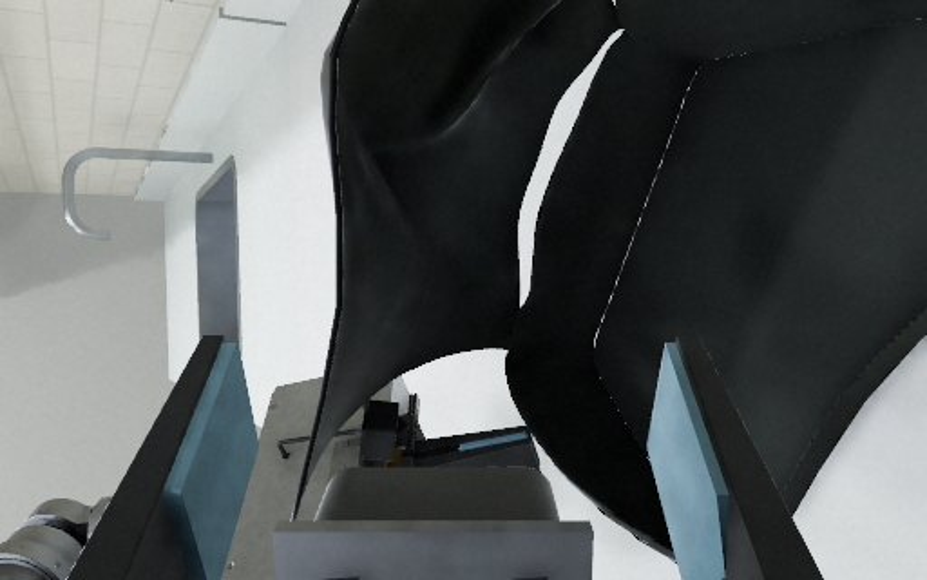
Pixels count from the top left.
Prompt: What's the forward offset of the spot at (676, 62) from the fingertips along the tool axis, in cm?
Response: Approx. 27.8 cm.

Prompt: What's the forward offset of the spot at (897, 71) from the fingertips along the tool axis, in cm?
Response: Approx. 18.8 cm.

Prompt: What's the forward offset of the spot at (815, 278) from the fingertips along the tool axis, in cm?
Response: Approx. 17.3 cm.

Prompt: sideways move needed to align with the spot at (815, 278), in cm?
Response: Should be 15.9 cm right.

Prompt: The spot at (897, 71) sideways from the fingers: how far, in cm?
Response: Close to 17.5 cm right.

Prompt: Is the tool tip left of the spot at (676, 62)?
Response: yes

